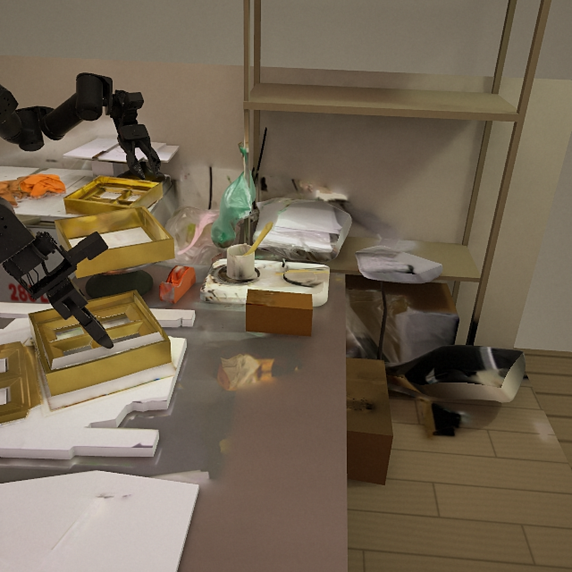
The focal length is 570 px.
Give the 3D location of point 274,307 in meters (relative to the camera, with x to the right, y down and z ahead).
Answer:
(-0.028, 0.052, 1.419)

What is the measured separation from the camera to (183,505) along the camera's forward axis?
0.969 metres

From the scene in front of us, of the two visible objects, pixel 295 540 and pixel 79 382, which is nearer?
pixel 295 540

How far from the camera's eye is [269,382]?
128.2 cm

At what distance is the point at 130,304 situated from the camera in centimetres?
145.2

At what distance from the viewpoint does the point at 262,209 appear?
2393 millimetres

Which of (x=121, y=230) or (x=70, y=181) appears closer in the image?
(x=121, y=230)

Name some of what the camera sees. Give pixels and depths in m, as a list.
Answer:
- gold box tray [121,362]: 1.233 m
- gold compartment tray [147,337]: 1.253 m
- brown rectangular block [277,311]: 1.425 m

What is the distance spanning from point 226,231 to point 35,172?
3.162 ft

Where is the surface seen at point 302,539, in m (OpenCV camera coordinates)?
(0.027, 0.412, 0.931)

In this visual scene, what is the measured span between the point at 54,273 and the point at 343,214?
1.421m

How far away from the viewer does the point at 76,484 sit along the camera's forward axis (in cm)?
100.3

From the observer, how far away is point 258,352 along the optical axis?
4.539 ft

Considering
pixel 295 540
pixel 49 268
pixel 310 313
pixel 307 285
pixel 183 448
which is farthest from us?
pixel 49 268

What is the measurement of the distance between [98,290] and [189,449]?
0.667 meters

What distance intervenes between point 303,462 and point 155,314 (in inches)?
23.94

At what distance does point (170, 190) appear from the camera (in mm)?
2468

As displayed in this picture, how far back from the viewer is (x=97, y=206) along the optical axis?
2.017 meters
